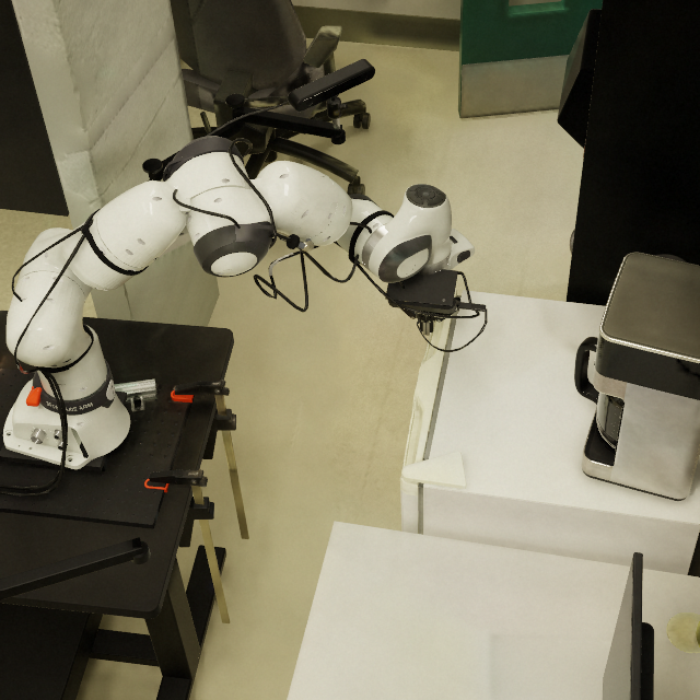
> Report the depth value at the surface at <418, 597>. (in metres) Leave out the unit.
2.26
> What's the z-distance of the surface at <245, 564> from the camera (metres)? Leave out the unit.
3.17
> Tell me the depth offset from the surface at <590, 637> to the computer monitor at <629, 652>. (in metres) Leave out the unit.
-0.56
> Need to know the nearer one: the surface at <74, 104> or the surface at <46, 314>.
surface at <46, 314>
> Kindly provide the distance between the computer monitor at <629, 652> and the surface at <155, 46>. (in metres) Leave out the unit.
1.90
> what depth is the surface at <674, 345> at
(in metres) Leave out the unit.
1.98
